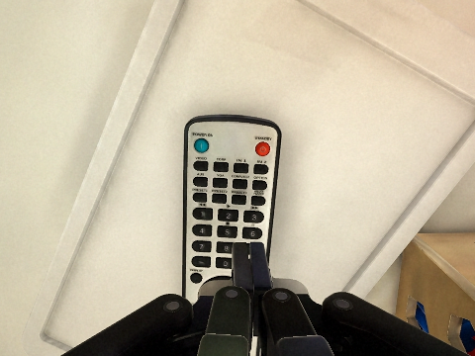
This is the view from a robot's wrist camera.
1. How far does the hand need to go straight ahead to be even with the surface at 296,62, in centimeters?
Approx. 4.5 cm.
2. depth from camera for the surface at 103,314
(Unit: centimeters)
Approx. 22.2 cm.
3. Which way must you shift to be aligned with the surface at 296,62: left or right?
Right.
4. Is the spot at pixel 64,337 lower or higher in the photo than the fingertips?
Lower.
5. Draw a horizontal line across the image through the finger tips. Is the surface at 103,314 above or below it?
Below.
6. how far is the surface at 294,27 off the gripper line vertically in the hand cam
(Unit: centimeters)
Up 11.2 cm.
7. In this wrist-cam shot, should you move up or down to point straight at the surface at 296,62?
Up.
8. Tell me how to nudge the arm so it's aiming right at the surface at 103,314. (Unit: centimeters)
Left 10.0 cm, down 7.7 cm.
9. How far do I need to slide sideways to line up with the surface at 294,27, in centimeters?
Right 2.6 cm.
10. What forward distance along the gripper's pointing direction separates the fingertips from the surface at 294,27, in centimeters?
Approx. 4.4 cm.
